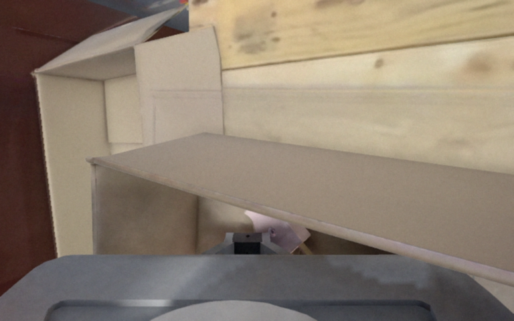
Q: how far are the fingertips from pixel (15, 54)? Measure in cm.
39
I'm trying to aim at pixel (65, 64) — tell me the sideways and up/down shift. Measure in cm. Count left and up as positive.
(22, 14)
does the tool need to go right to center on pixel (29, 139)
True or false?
false
